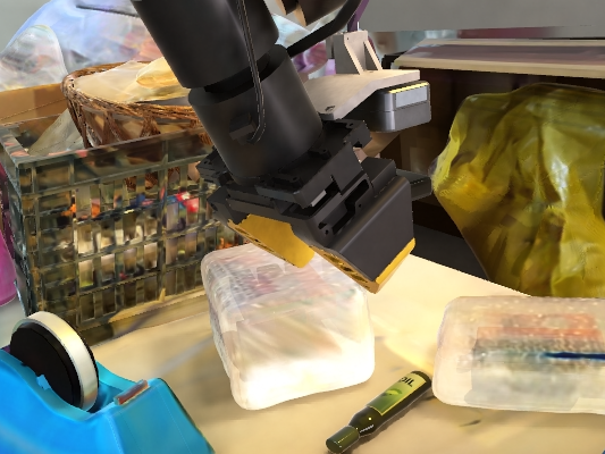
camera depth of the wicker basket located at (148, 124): 77cm.
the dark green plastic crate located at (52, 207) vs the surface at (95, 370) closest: The surface at (95, 370).
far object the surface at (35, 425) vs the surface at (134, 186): The surface at (134, 186).
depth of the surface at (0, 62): 116cm.
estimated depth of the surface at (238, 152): 37cm.
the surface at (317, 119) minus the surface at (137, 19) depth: -98cm.
